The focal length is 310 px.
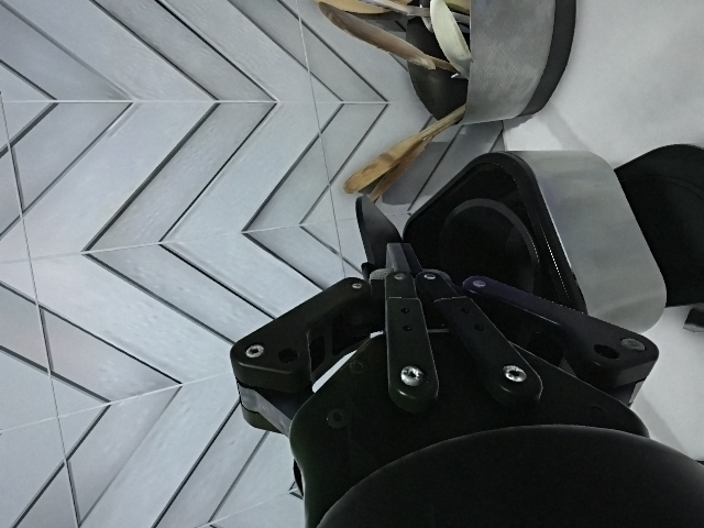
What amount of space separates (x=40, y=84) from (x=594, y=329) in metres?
0.469

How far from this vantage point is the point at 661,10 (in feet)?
0.971

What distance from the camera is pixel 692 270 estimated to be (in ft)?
0.888

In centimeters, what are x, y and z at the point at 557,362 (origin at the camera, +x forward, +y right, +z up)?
(11.1, 7.3, -3.5)

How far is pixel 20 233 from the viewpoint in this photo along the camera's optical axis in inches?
11.39

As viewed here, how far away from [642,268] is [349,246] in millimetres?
272

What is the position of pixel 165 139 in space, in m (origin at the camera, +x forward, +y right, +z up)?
(0.332, -0.198, 0.133)

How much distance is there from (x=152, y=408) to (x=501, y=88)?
0.513 m

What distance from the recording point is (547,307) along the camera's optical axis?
4.25 inches

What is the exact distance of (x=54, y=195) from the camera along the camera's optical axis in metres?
0.299

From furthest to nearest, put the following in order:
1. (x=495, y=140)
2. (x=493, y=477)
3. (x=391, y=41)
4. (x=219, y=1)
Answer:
(x=495, y=140), (x=219, y=1), (x=391, y=41), (x=493, y=477)

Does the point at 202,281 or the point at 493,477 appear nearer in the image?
the point at 493,477

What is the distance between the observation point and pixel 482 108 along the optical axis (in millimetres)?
370

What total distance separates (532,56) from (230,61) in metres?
0.343

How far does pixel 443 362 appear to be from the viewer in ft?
0.289

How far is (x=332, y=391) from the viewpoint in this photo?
0.259ft

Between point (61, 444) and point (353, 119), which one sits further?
point (353, 119)
